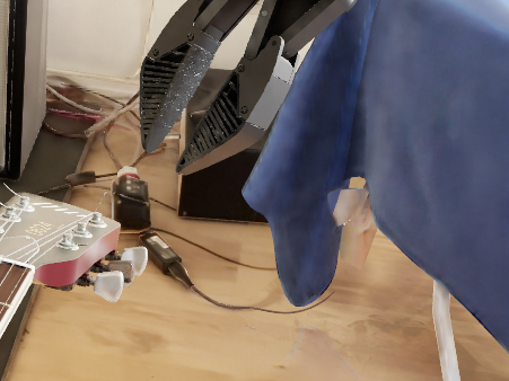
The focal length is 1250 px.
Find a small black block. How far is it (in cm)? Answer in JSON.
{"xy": [124, 189], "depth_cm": 222.5}
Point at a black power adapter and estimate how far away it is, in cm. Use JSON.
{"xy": [164, 254], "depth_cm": 216.4}
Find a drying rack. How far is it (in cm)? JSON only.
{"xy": [448, 362], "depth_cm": 136.4}
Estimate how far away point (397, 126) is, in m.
1.364
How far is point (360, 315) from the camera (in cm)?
210.8
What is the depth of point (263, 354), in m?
2.009
